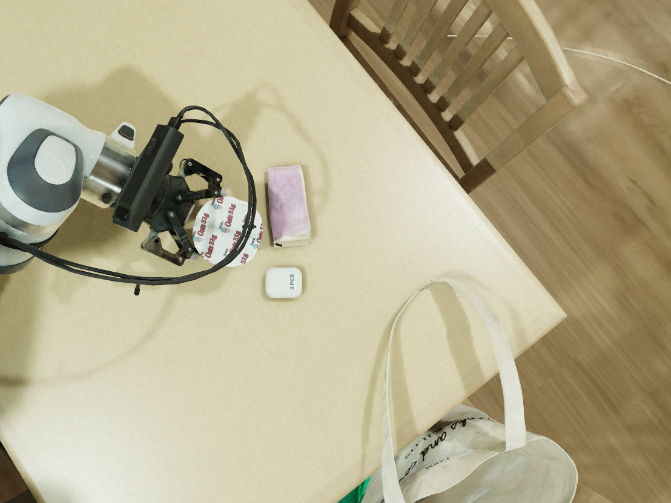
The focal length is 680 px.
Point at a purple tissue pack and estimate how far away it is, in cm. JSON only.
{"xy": [290, 186], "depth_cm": 101.7}
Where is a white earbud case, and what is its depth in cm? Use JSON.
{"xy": [282, 278], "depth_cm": 98.4}
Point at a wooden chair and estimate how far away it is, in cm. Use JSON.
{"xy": [570, 94], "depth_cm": 97.3}
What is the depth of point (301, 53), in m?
1.09
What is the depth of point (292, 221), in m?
1.00
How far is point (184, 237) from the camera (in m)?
0.93
